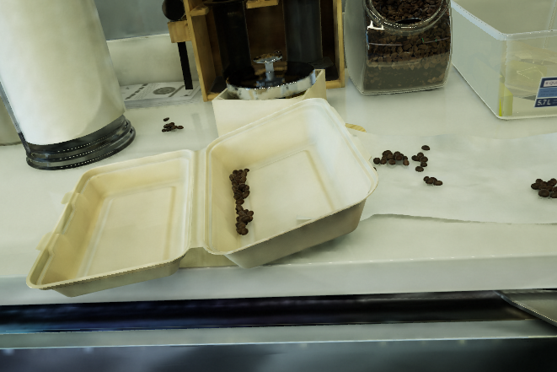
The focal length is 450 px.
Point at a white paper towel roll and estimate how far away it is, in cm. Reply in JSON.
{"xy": [34, 10], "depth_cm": 53.7}
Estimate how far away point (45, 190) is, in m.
0.588
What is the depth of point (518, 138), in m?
0.535
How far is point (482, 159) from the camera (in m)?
0.508
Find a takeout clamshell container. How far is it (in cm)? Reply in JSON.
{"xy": [106, 239], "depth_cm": 46.1}
